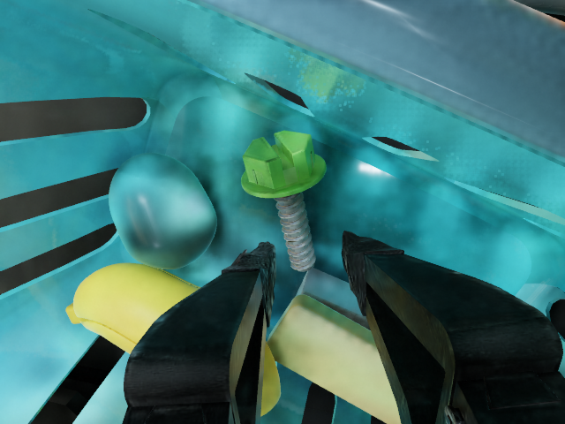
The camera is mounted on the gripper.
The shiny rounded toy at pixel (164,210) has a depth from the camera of 14.7 cm.
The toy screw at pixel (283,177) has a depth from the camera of 13.8 cm.
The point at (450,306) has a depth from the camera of 7.9 cm.
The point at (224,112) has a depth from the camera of 16.3 cm.
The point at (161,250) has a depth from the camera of 14.8 cm.
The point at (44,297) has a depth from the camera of 16.1 cm.
